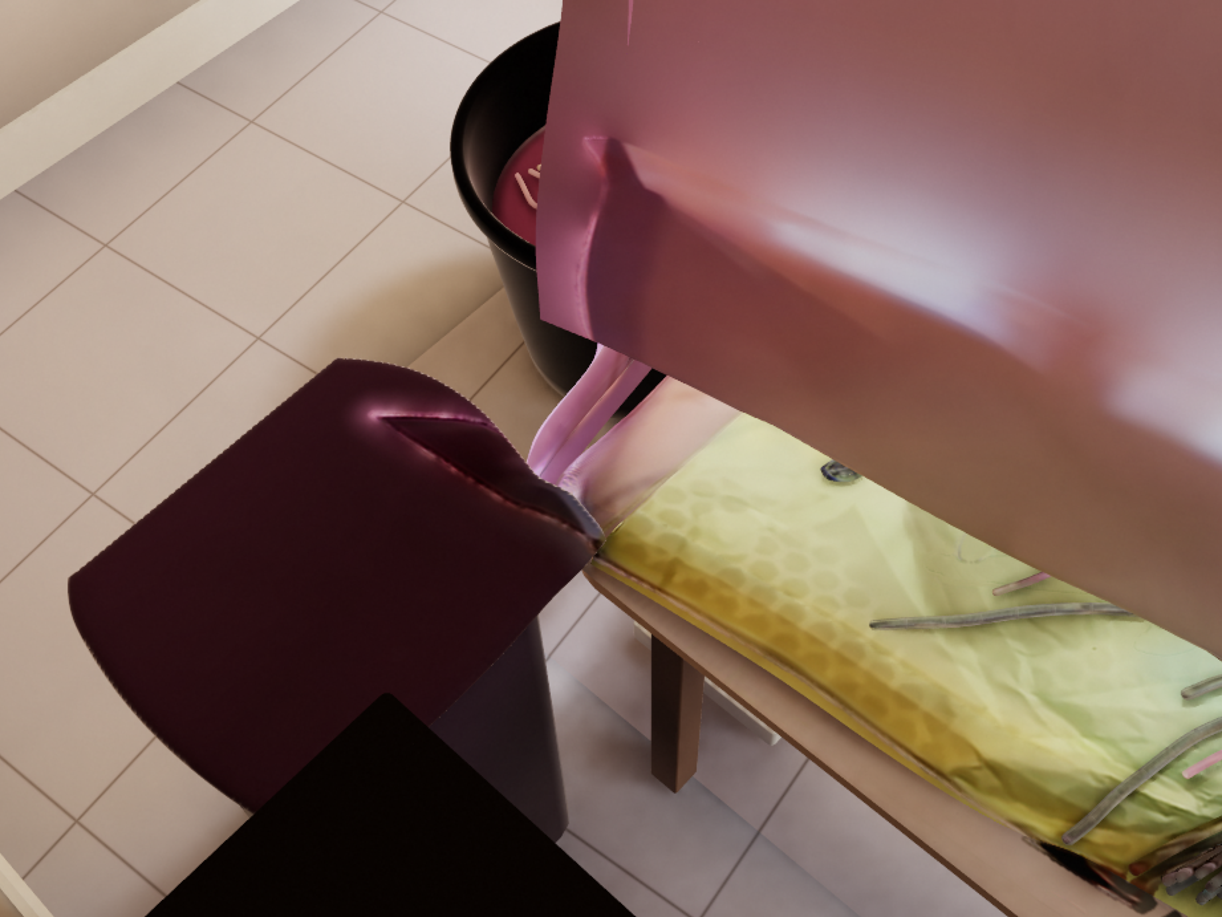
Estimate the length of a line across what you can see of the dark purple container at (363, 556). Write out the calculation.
Real size: about 33.4 cm
Edge pixels: (151, 731), (508, 439)
Apparent size = sqrt((508 - 151)^2 + (731 - 439)^2) = 461 px
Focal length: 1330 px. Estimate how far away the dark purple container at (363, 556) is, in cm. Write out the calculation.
Distance from the camera = focal length * real size / apparent size = 1330 * 33.4 / 461 = 96.4 cm
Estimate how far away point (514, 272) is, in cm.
145.9
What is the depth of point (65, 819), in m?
1.412
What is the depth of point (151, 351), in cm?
174.8
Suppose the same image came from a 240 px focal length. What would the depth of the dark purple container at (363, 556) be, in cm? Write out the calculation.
Distance from the camera = focal length * real size / apparent size = 240 * 33.4 / 461 = 17.4 cm
